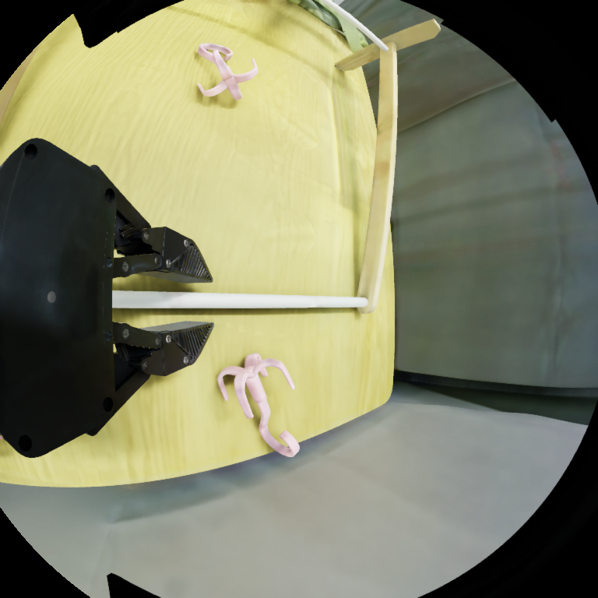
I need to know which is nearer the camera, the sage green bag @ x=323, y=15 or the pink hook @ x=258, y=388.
Going with the pink hook.
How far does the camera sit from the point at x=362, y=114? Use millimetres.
Around 389 millimeters.
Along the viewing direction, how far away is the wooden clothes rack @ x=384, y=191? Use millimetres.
Around 297 millimeters.
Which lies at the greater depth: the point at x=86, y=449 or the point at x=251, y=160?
The point at x=251, y=160, by depth.
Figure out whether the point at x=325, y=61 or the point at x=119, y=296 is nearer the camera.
Closer: the point at x=119, y=296
